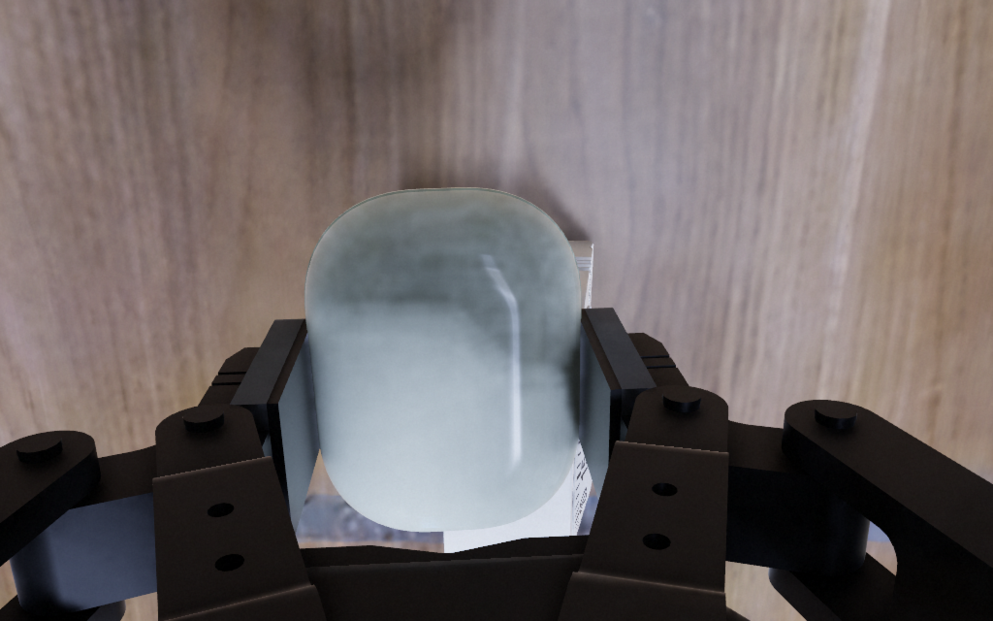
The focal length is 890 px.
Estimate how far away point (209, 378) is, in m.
0.292
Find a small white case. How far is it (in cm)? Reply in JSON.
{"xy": [413, 328], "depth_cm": 13.7}
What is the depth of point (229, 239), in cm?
27.5
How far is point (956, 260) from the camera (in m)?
0.287
